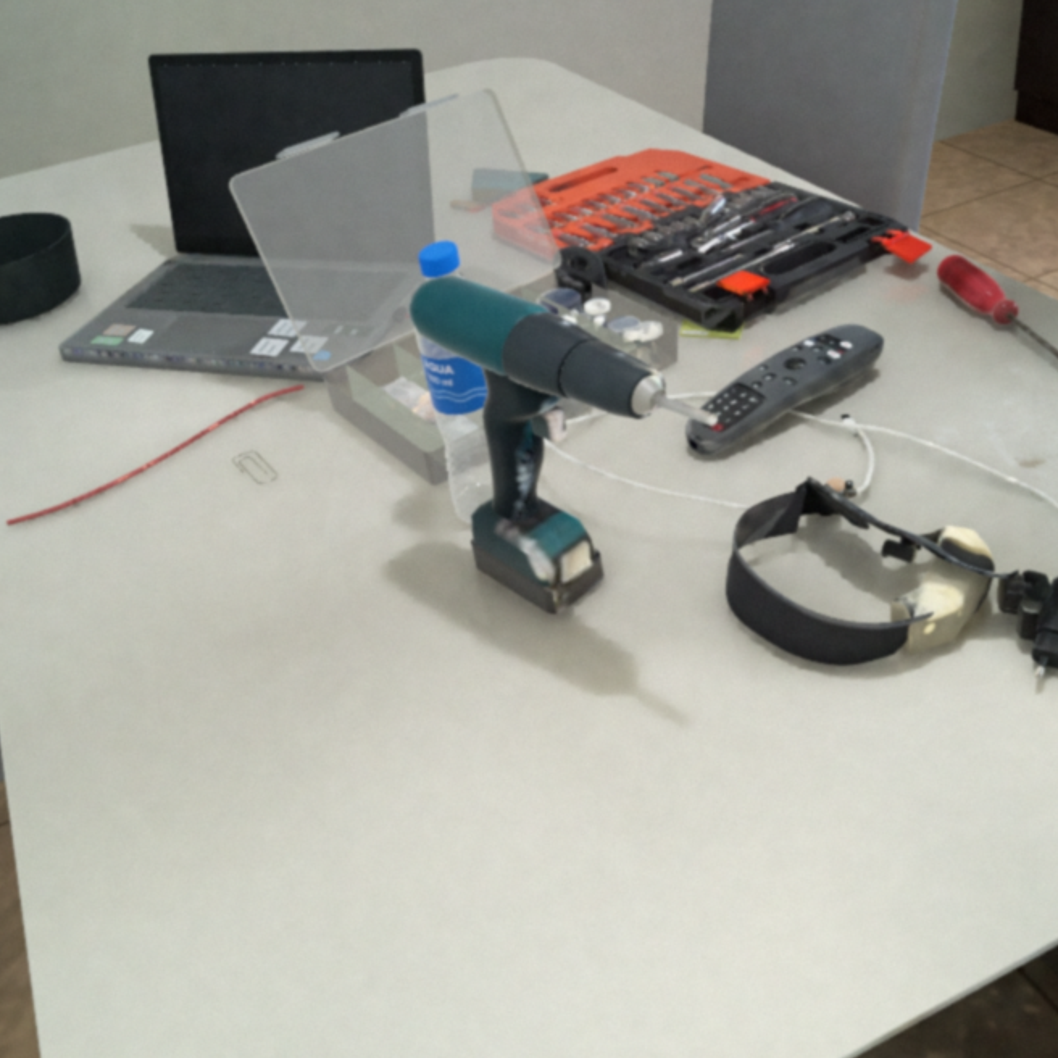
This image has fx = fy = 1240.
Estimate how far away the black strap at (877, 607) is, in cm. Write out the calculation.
Actual size: about 8.9 cm
Endpoints: (859, 664), (904, 530)
Size in the image = sqrt((904 - 859)^2 + (664 - 530)^2) = 141 px
Depth = focal length * actual size / size in the image = 1240 * 8.9 / 141 = 78.3 cm
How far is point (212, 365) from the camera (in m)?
1.172
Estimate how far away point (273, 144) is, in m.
1.307
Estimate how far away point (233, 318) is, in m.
1.237
